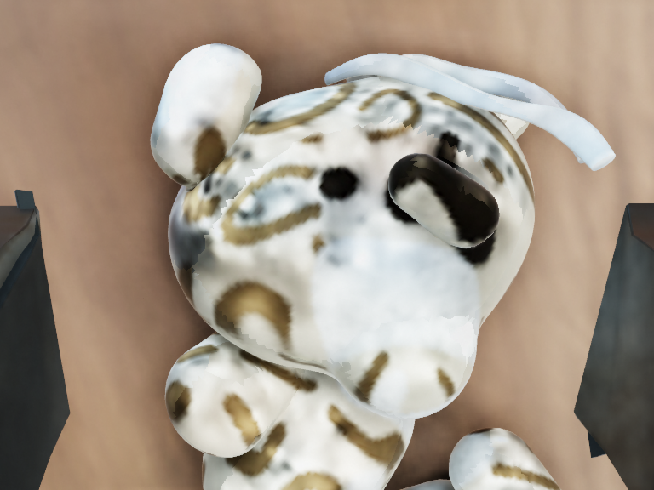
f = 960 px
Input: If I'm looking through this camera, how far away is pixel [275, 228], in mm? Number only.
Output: 102
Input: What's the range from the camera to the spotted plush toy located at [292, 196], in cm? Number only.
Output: 10.2
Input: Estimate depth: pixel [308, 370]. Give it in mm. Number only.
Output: 120
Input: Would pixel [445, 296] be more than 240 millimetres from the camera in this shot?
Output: no
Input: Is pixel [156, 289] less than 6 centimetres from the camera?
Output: no
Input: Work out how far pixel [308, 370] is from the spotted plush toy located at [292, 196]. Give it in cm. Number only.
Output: 2.8
